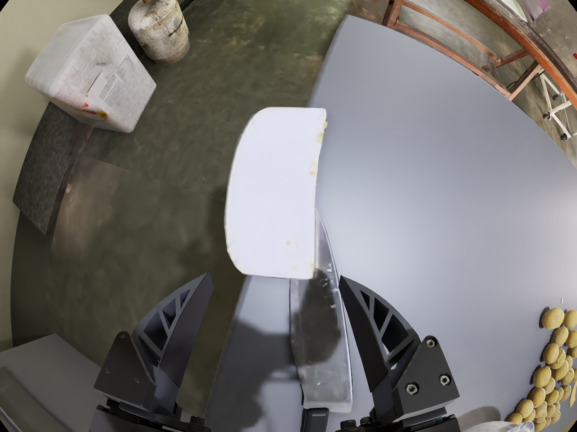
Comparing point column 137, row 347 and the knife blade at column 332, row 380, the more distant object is the knife blade at column 332, row 380.
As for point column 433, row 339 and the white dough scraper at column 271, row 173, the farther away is the white dough scraper at column 271, row 173.
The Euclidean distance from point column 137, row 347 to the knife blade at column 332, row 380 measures 0.16 metres.
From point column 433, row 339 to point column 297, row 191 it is 0.14 metres.
